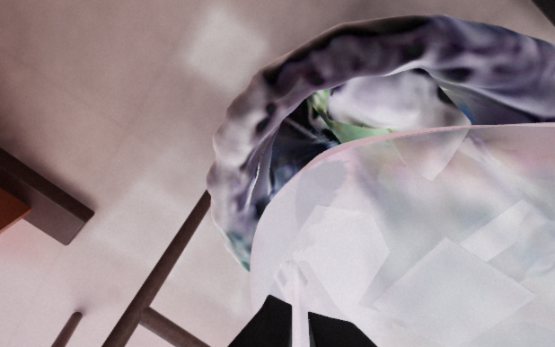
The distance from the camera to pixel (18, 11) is 15.1 inches.
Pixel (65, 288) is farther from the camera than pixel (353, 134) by 12.1 inches.
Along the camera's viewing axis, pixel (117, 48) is 15.8 inches out.
